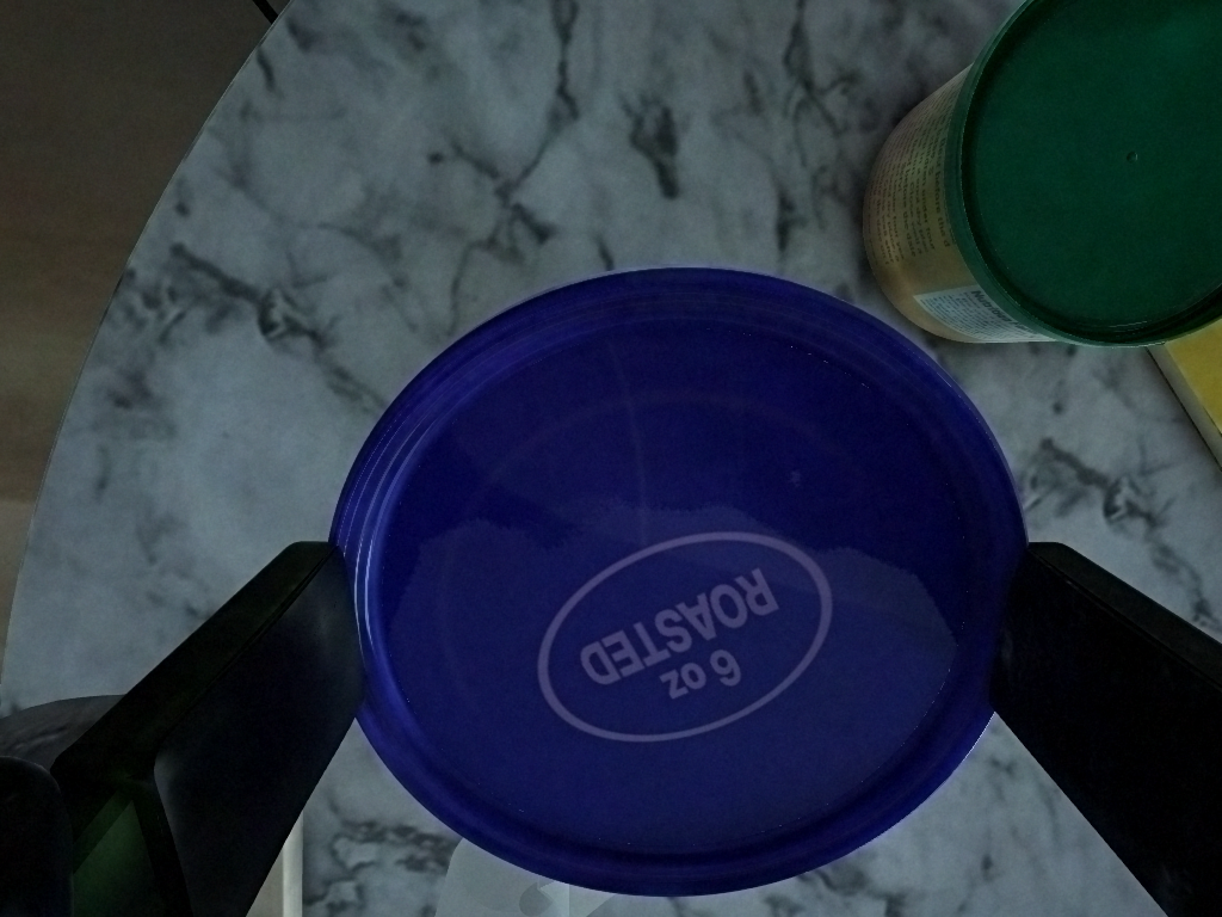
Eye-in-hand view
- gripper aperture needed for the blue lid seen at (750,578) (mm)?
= 82
